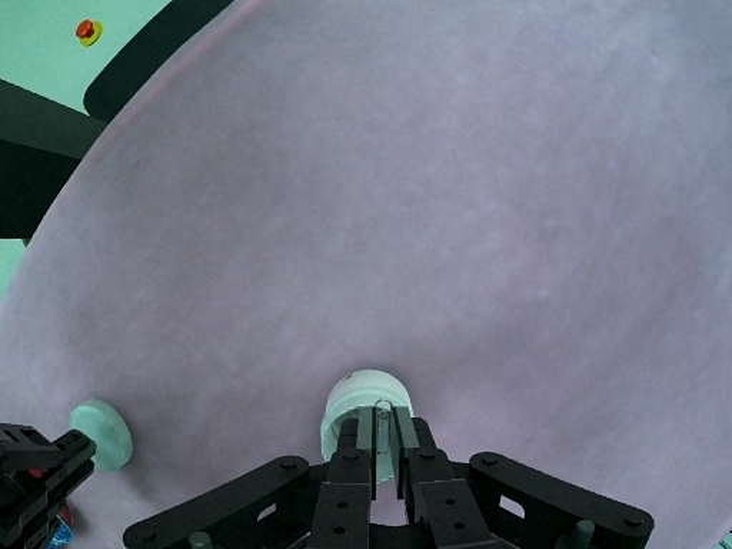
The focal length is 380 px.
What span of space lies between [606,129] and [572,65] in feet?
0.16

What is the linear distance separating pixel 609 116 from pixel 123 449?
1.312 ft

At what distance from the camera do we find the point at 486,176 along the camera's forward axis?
0.20 m

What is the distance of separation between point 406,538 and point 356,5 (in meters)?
0.26

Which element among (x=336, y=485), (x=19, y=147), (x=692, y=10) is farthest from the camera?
(x=19, y=147)

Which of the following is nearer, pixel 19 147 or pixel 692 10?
pixel 692 10

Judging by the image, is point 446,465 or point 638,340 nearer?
point 446,465

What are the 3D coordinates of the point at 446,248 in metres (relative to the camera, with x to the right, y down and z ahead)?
(0.045, -0.015, 0.208)

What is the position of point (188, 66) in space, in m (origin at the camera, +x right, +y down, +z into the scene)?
(-0.114, -0.133, 0.200)

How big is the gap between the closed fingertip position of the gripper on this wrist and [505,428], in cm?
11.5

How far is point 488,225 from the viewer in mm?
207

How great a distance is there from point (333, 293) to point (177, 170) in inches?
4.77

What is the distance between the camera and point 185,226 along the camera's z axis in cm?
20.8

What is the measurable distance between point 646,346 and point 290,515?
0.820 feet

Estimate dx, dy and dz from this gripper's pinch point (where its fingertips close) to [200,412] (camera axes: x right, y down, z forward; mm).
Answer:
(-113, 24, 74)

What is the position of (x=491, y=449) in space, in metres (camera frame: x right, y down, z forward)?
(0.081, 0.113, 0.219)

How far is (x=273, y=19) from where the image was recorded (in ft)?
0.65

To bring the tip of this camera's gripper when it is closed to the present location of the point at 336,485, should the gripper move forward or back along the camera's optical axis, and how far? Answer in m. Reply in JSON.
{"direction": "back", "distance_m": 0.060}

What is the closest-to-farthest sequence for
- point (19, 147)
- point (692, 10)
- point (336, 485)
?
point (336, 485)
point (692, 10)
point (19, 147)

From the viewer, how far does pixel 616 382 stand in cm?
21.5

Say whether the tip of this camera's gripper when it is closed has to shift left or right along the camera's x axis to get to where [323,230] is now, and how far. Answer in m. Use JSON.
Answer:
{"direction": "left", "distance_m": 0.030}

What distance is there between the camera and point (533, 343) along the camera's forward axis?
0.21 metres

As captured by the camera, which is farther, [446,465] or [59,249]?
[59,249]

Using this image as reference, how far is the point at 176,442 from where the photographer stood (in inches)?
8.67

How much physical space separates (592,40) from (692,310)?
0.21 metres

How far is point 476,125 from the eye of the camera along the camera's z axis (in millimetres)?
202

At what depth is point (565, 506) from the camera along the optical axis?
0.07 metres
